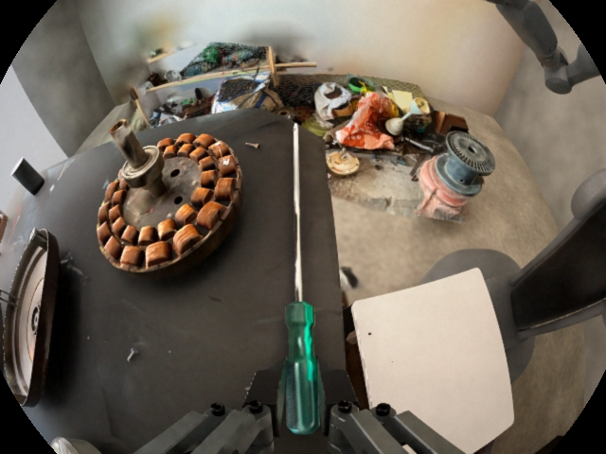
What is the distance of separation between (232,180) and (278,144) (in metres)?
0.11

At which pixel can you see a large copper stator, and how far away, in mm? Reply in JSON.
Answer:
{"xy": [156, 205], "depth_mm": 158}

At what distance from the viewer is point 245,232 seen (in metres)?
0.19

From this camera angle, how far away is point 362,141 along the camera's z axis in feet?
3.87

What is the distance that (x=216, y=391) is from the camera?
12.7cm

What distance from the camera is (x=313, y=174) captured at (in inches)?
8.99

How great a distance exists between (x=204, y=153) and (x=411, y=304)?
37.6 centimetres

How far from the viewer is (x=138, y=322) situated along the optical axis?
0.15 m

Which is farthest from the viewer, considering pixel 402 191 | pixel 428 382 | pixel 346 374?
pixel 402 191

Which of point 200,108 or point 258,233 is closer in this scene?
point 258,233

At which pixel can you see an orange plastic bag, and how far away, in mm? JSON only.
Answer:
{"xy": [352, 135], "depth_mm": 1165}

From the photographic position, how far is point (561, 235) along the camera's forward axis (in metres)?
0.27

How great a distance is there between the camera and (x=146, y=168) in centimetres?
13.1

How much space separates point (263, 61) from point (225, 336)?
1.50 m

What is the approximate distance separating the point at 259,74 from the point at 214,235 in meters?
1.47

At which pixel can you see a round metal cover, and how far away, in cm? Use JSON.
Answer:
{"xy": [43, 251], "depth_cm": 15.8}

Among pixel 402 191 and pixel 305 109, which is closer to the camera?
pixel 402 191

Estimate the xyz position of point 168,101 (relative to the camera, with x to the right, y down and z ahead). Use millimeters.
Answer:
(-987, -918, 1313)

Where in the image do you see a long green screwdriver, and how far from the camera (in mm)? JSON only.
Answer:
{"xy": [298, 315], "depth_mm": 126}

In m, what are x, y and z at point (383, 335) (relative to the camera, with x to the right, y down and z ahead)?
(0.126, 0.171, 0.322)

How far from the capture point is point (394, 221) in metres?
1.06
